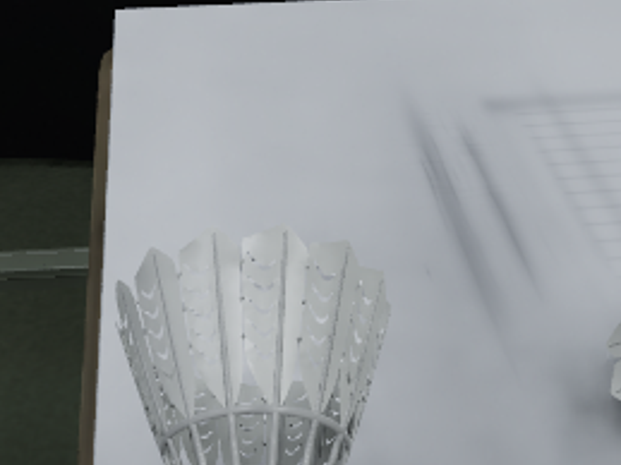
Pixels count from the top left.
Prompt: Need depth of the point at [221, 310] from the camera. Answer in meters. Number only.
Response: 0.17

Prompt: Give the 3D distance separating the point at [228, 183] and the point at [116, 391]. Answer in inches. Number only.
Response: 4

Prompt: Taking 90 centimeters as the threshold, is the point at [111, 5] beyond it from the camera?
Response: yes

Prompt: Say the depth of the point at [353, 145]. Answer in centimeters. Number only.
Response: 38

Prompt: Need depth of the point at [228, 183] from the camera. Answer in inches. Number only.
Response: 14

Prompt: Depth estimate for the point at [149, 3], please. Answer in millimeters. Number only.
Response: 1433

